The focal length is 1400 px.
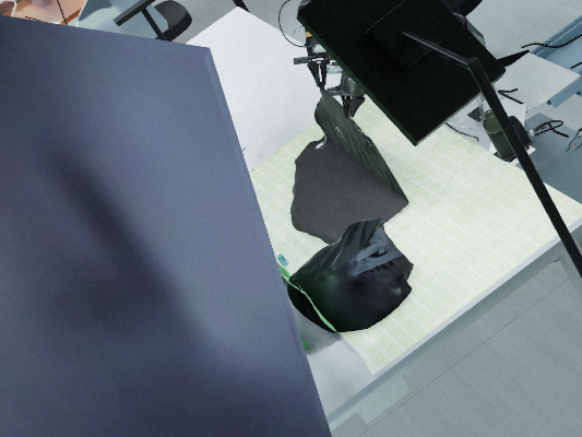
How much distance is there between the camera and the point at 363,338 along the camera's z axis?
11.700 ft

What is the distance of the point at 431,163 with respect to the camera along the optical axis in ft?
13.391

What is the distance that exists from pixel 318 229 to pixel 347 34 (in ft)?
3.563

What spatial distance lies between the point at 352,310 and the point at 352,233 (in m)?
0.229

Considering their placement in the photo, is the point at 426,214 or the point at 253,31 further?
the point at 253,31

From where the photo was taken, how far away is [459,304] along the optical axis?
3471 millimetres

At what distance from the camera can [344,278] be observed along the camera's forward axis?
360.6 cm

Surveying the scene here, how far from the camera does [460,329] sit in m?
3.504

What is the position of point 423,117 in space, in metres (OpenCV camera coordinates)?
(0.288, -0.220, 3.047)

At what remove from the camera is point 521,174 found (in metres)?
3.791

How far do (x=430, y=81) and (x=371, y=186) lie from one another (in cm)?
106.9

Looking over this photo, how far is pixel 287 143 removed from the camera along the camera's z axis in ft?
15.308

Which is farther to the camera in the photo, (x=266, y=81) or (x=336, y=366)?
(x=266, y=81)

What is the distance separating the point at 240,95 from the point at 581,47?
140.8 cm

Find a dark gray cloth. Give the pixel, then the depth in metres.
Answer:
(329, 167), 4.342 metres

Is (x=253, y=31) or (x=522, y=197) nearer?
(x=522, y=197)

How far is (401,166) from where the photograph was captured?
4.157m

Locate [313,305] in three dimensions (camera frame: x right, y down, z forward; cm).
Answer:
(5.8, 22.1, 356.1)
